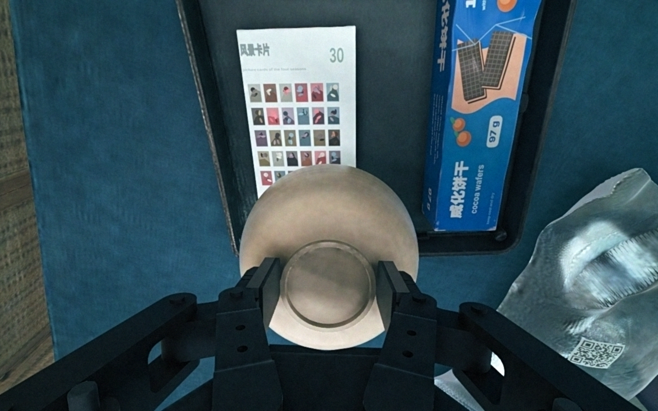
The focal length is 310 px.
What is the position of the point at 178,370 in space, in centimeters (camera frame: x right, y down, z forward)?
(-4.8, 5.3, 9.8)

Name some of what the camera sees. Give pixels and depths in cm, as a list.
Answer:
- blue cookie box (474,98): 22.7 cm

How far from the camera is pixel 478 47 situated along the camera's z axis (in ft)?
0.701

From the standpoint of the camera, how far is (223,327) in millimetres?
80

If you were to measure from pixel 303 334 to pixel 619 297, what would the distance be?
0.308 meters

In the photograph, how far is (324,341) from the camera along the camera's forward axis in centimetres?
16.5

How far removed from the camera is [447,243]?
1.039 feet

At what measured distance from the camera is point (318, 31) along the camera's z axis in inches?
9.39

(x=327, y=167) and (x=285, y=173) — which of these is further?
(x=285, y=173)

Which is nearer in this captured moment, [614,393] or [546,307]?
[614,393]

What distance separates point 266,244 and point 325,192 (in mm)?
41

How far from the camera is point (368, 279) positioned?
15.4 centimetres

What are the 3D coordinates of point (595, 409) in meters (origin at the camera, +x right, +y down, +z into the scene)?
(0.055, 0.042, 0.063)

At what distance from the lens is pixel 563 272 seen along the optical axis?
11.90 inches

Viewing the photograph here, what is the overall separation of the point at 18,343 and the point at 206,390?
3.507 feet

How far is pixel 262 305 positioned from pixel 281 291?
3.5 cm

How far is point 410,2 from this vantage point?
0.242m

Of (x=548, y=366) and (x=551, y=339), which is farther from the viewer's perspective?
(x=551, y=339)
